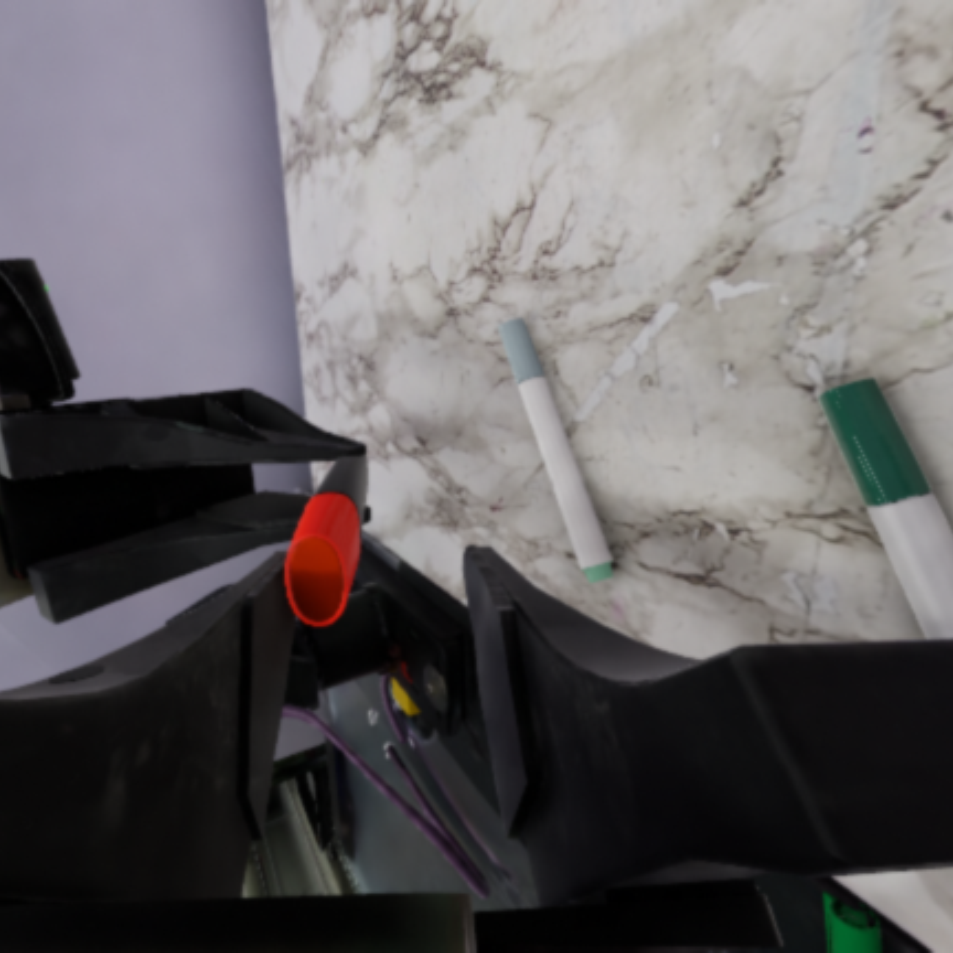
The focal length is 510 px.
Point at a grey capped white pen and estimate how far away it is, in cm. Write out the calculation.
Pixel: (579, 532)
Endpoints: (528, 379), (602, 579)
Size in the image = √((602 − 528)² + (579 − 379)²) = 213 px
Actual size ≈ 9.2 cm
Depth = focal length × actual size / size in the image = 510 × 9.2 / 213 = 22.0 cm
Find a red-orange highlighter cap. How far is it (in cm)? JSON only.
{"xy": [329, 576], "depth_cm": 12.7}
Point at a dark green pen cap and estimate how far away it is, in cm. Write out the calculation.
Pixel: (870, 435)
Endpoints: (846, 384), (899, 500)
Size in the image = √((899 − 846)² + (500 − 384)²) = 128 px
Actual size ≈ 3.0 cm
Depth = focal length × actual size / size in the image = 510 × 3.0 / 128 = 12.0 cm
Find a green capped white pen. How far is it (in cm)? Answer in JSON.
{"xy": [914, 521], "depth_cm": 12.0}
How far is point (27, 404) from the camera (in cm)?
18.5
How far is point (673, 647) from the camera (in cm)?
19.6
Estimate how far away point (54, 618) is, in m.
0.183
